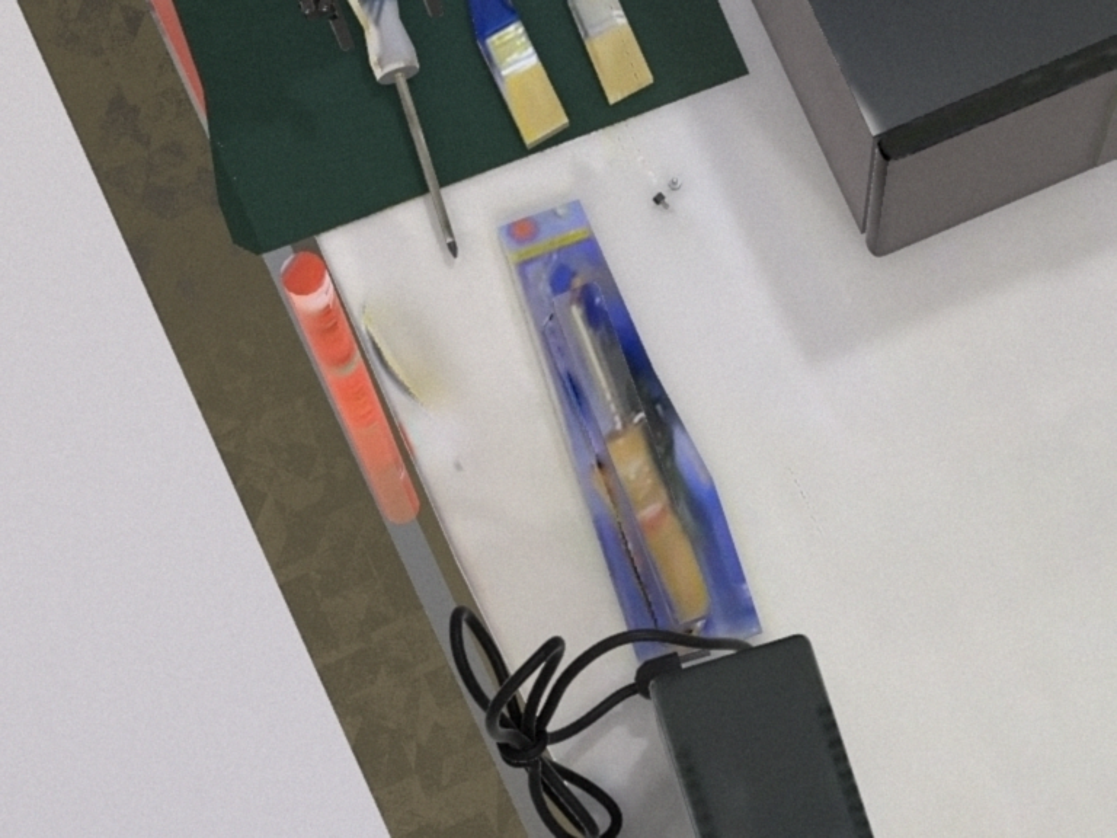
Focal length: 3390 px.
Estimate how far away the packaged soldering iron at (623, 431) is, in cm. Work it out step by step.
Real span ≈ 6.7 cm
Edges: (568, 449), (677, 414)
Span in pixels = √((677 − 568)² + (449 − 414)²) = 114 px
Distance = focal length × real span / span in pixels = 3390 × 6.7 / 114 = 199.2 cm
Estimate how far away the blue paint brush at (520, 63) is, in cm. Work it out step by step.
Real span ≈ 2.9 cm
Edges: (494, 77), (537, 56)
Span in pixels = √((537 − 494)² + (77 − 56)²) = 48 px
Distance = focal length × real span / span in pixels = 3390 × 2.9 / 48 = 204.8 cm
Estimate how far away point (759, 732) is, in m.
1.81
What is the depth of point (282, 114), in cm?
206.1
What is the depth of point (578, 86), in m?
2.06
